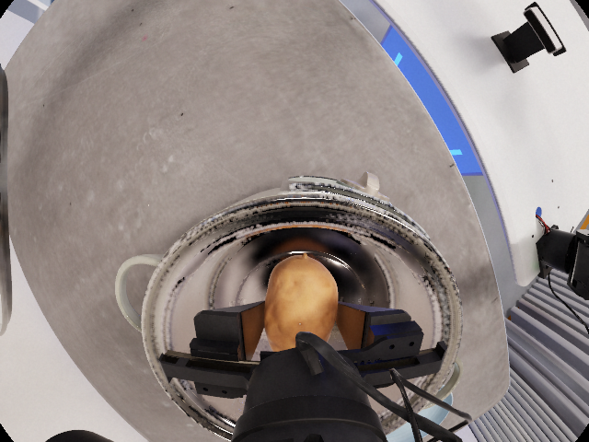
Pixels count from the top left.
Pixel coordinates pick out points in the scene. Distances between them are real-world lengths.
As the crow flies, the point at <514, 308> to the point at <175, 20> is 188 cm.
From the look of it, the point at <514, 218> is 25 cm from the camera.
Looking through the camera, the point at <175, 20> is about 23 cm away.
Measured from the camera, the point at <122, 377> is 31 cm away.
